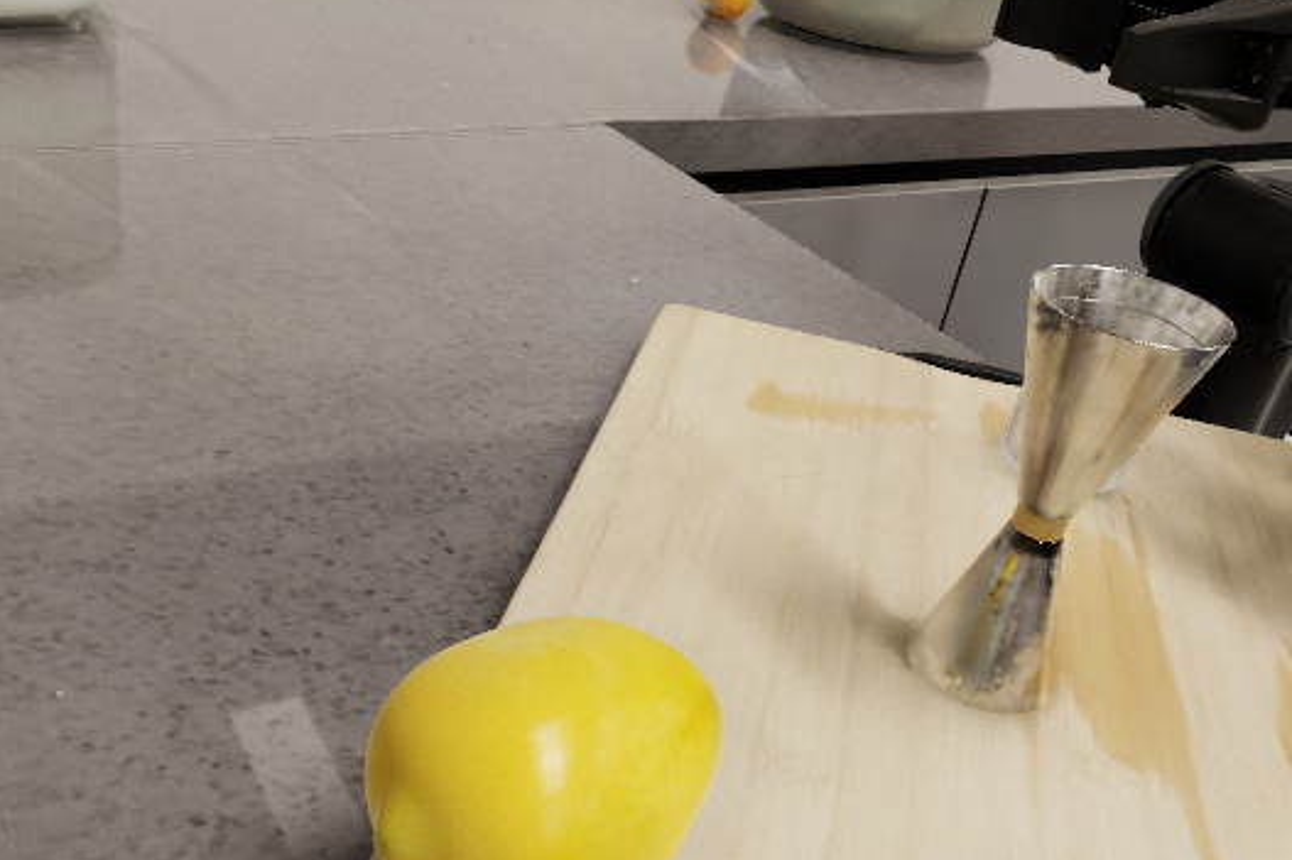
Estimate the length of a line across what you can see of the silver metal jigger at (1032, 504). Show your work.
Physical span: about 12.1 cm
Edge pixels: (937, 690), (1149, 276)
Apparent span = sqrt((1149 - 937)^2 + (690 - 276)^2) = 465 px
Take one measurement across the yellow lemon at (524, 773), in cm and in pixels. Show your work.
Physical span: about 6.5 cm
Edge pixels: (384, 703), (678, 850)
Apparent span = sqrt((678 - 384)^2 + (850 - 703)^2) = 329 px
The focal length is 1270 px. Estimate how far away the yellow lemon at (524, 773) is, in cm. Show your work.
Depth = focal length * physical span / apparent span = 1270 * 6.5 / 329 = 25.1 cm
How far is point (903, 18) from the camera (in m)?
1.087
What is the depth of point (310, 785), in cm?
32.5
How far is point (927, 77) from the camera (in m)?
1.069
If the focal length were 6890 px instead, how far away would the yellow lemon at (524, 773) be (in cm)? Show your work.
Depth = focal length * physical span / apparent span = 6890 * 6.5 / 329 = 136.1 cm
